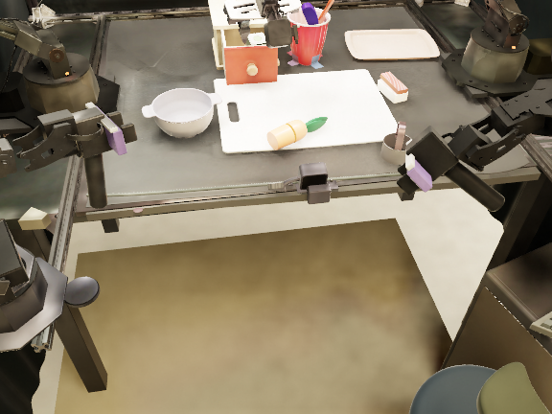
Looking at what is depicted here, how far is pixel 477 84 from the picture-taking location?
111.6 centimetres

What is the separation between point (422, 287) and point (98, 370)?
3.357 ft

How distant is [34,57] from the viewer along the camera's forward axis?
48.62 inches

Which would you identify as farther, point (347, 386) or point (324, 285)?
point (324, 285)

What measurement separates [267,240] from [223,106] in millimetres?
829

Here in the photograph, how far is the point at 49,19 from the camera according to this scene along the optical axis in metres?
1.346

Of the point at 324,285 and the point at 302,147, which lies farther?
the point at 324,285

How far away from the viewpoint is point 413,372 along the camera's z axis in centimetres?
147.3

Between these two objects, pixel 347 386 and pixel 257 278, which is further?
pixel 257 278

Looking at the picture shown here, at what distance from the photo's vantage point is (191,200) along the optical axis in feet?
2.903

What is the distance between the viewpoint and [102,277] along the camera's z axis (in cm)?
171.1

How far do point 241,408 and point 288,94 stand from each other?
84.8 cm

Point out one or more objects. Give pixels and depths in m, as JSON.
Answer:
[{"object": "rectangular tray", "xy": [409, 39], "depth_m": 1.319}, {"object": "orange toy carrot", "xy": [299, 131], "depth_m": 0.974}, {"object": "bowl", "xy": [180, 110], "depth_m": 1.061}]

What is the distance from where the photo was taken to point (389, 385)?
4.736ft

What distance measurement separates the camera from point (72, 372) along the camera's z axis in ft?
4.813

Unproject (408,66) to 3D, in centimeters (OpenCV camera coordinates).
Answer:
(31.9, -33.7, 122.6)

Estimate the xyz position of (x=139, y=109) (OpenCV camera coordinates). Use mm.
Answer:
(-286, -204, 1080)

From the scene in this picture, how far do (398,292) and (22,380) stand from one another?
3.628 feet
